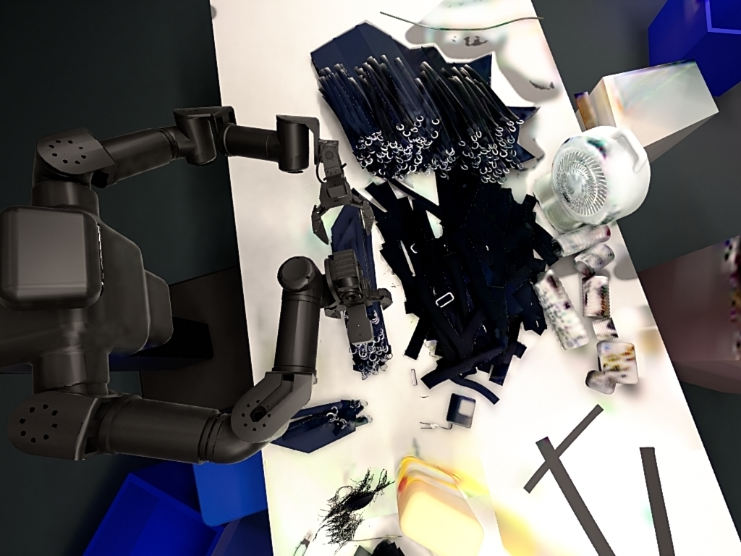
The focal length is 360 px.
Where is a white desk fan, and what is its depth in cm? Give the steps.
Location: (608, 189)
Endpoints: (537, 202), (646, 155)
Apparent size = √((646 − 537)² + (202 − 155)²) = 119 px
Real size ≈ 30.2 cm
Distance = focal length × real size ÷ apparent size = 360 × 30.2 ÷ 119 = 91.4 cm
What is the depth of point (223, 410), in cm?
143.3
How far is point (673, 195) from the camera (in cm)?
190.6
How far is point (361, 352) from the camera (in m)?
1.01
